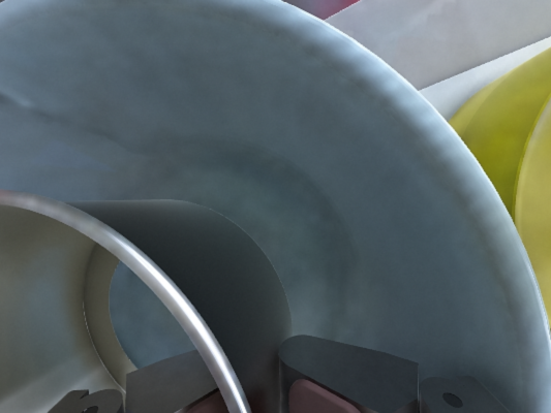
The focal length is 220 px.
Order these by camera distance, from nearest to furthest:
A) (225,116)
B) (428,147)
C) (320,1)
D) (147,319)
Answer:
(428,147), (225,116), (147,319), (320,1)

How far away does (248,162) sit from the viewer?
174 mm

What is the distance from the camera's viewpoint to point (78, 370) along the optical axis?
6.51 inches

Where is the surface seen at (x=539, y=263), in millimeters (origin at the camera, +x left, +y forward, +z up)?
(-105, 84, -23)

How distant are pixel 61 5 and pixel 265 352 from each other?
143 millimetres

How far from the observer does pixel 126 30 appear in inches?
3.44

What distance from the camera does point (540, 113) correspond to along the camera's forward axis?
0.08 meters

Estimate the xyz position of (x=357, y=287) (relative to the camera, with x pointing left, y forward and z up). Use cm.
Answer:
(-6.0, 16.1, -5.9)

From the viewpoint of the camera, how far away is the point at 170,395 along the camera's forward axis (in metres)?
0.08

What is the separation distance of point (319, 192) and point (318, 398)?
0.11 metres

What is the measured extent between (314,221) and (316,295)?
2.42 inches

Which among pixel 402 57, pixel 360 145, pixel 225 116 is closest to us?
pixel 360 145

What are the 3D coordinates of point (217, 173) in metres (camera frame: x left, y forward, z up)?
(0.046, 0.184, 0.026)

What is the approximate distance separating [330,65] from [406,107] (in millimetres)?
26

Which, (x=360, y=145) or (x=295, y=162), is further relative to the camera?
(x=295, y=162)

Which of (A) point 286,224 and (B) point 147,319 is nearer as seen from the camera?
(A) point 286,224

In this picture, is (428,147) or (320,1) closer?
(428,147)

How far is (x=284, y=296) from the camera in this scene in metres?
0.13

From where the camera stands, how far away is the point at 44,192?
16.0 centimetres

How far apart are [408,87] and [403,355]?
0.428ft

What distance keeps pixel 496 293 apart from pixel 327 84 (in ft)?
0.28

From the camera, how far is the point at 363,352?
91mm

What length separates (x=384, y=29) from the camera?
0.509ft
